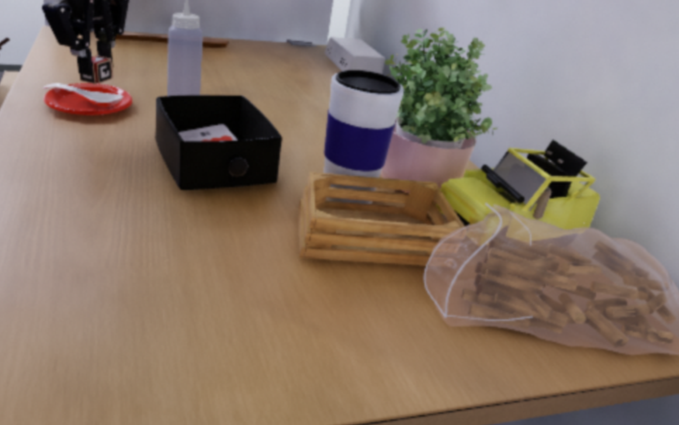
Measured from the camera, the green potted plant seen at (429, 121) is 725 mm away.
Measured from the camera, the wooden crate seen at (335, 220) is 595 mm away.
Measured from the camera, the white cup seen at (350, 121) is 659 mm away.
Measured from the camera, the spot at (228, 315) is 513 mm away.
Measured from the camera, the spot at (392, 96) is 647 mm away.
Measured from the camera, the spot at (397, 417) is 452 mm away.
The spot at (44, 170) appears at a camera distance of 677 mm.
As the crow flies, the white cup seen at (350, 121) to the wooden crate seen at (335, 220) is 133 mm.
